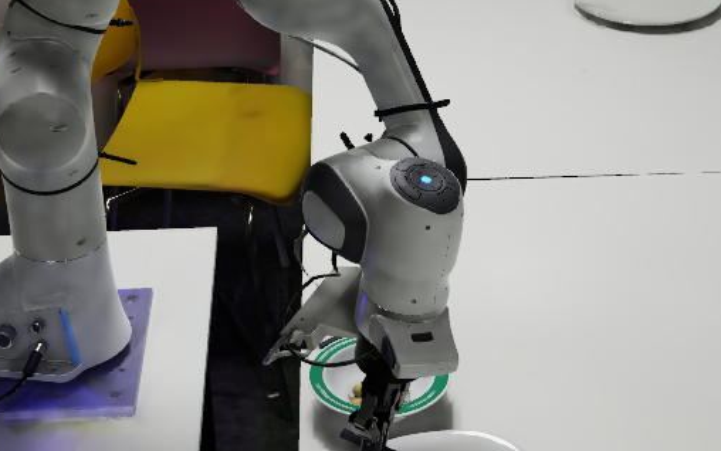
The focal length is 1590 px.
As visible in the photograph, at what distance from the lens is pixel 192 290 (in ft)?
6.719

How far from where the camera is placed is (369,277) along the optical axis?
1539 mm

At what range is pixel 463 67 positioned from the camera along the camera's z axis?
8.679 ft

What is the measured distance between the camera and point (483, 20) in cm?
280.7

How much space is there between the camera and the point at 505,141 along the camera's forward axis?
7.942ft

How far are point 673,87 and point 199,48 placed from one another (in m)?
1.201

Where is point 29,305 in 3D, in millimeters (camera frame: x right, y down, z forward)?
(-383, 93, 1825)

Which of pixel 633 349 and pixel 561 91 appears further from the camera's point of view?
pixel 561 91

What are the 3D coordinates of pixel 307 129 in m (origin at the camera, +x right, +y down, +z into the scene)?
(-0.105, -0.188, 3.121)

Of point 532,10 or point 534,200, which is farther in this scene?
point 532,10

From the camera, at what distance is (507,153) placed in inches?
93.94

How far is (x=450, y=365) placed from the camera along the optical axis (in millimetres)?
1526

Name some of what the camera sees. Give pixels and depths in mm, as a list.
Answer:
- white bowl [452, 448]: 1748 mm

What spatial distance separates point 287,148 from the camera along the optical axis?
9.983 feet

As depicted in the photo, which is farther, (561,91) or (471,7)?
(471,7)

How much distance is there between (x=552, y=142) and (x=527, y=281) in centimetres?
38.9

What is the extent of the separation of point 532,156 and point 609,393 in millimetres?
583

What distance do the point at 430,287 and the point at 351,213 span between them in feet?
0.340
